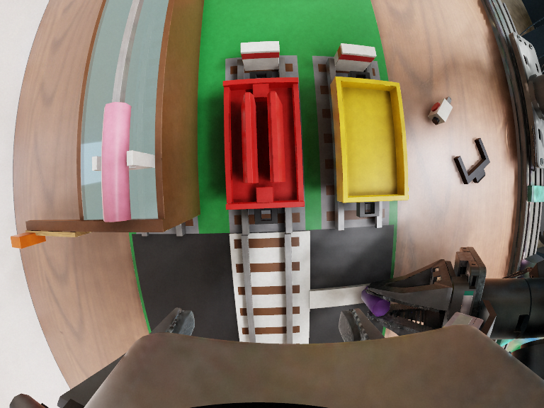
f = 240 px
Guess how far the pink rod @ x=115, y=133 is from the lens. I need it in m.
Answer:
0.109 m
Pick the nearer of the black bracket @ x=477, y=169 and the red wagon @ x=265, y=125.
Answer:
the red wagon
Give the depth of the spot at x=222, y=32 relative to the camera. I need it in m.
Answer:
0.205 m
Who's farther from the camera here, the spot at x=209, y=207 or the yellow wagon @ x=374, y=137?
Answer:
the spot at x=209, y=207
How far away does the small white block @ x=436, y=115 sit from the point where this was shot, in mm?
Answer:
204 mm
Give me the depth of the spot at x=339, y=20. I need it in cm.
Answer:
20.4 cm
